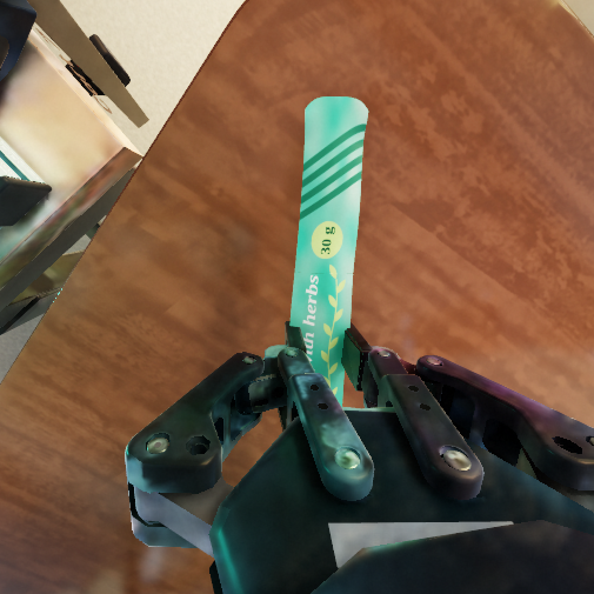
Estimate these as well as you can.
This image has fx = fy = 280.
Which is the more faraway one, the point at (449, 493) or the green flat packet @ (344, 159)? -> The green flat packet @ (344, 159) sits farther back.
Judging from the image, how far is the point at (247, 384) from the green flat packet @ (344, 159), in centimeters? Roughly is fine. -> Estimated: 11 centimeters.
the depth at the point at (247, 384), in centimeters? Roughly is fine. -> 11 centimeters from the camera.
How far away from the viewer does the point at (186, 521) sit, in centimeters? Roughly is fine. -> Maybe 7 centimeters.
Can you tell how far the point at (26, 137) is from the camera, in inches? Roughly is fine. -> About 6 inches from the camera.
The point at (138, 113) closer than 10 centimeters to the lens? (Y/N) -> N
